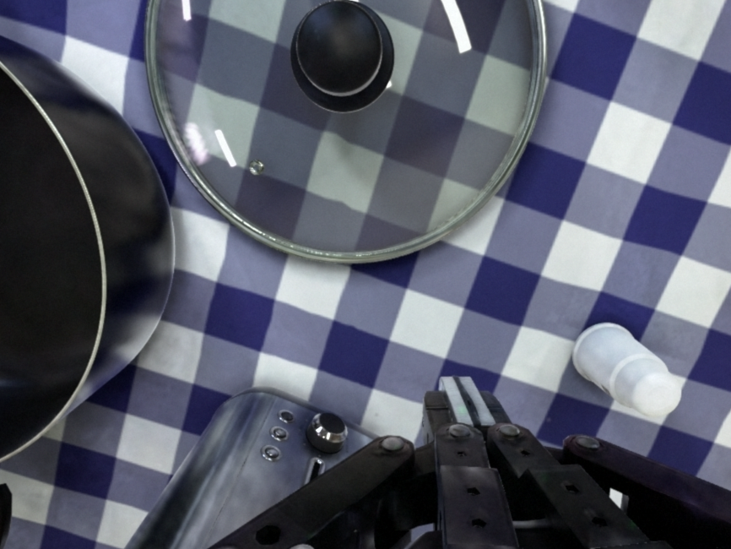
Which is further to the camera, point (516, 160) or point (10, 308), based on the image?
point (10, 308)

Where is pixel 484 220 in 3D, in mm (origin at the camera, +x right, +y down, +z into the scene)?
(81, -37, 317)

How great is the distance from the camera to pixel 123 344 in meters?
0.27

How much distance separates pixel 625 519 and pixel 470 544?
0.03 meters

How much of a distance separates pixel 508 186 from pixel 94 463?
37.5 centimetres

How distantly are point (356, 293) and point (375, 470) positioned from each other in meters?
0.23

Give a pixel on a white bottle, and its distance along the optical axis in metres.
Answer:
(624, 368), 0.279 metres

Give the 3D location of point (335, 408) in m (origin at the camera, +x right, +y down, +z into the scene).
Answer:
(-0.022, 0.101, 0.350)

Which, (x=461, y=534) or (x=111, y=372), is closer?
(x=461, y=534)

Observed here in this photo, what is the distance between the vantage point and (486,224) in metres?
0.32

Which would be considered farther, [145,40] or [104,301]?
[145,40]

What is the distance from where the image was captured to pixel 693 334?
328 millimetres

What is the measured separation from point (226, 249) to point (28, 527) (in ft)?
0.95

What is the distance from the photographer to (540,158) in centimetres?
30.7

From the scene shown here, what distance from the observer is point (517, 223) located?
316 mm

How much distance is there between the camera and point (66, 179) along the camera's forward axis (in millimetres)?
319

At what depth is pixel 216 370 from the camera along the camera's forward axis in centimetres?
34.7

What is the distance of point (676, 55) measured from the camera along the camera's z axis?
291mm
